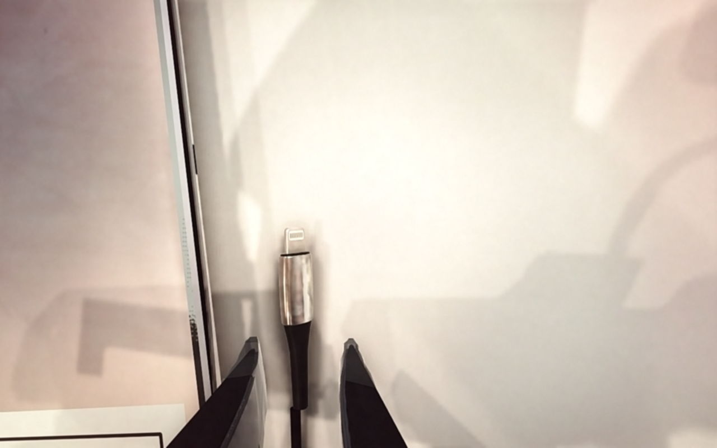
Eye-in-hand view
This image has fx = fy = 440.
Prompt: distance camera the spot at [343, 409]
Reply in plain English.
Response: The distance between the lens and the spot at [343, 409] is 8.4 centimetres.

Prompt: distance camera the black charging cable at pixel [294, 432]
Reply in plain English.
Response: The distance between the lens and the black charging cable at pixel [294, 432] is 12.3 centimetres.

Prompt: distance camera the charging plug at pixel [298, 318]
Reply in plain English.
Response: The distance between the lens and the charging plug at pixel [298, 318] is 12.0 centimetres.

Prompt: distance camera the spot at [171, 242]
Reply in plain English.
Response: The distance between the lens and the spot at [171, 242] is 11.3 centimetres.

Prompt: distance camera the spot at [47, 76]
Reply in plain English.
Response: The distance between the lens and the spot at [47, 76] is 12.1 centimetres.

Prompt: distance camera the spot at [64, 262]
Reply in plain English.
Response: The distance between the lens and the spot at [64, 262] is 11.9 centimetres.

